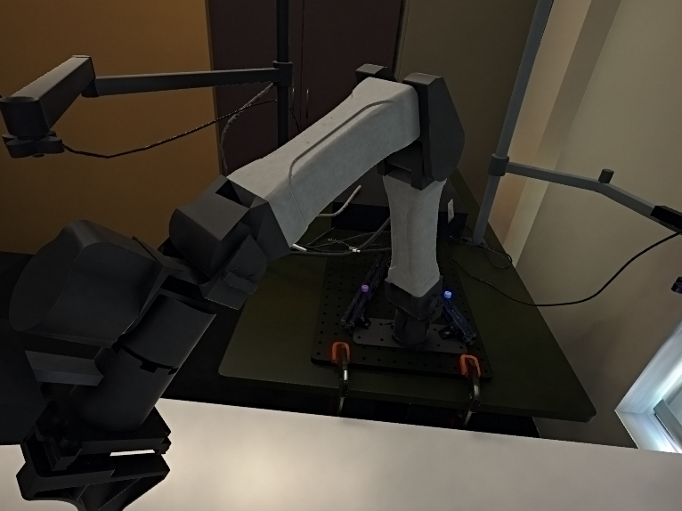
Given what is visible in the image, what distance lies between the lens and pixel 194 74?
618 mm

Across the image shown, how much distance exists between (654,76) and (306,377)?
1.217m

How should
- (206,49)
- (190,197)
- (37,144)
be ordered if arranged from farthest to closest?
(190,197) → (206,49) → (37,144)

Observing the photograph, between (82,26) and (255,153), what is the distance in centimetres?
86.9

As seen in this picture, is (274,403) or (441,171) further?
(274,403)

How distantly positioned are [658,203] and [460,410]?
811 mm

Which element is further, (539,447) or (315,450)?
(539,447)

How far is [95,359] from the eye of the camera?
0.277 metres

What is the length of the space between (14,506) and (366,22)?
1.755 m

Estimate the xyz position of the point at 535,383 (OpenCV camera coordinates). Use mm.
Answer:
(325, 214, 635)

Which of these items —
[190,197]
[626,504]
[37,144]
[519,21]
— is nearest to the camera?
[37,144]

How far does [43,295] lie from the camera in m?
0.216

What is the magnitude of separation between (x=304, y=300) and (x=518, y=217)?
1.218 metres

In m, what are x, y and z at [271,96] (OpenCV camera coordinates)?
(-0.316, -0.727, 1.741)

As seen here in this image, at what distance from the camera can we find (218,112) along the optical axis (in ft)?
5.874

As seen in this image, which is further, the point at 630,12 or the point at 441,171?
the point at 630,12

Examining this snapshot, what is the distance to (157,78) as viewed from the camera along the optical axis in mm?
573

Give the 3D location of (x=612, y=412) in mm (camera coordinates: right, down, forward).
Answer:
(755, 436, 1054)

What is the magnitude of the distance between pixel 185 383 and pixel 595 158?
1749 mm

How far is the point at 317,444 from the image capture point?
52.8 centimetres

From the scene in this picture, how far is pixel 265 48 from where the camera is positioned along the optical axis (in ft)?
5.380

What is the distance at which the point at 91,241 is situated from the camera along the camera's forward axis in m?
0.219

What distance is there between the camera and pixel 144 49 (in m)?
1.655
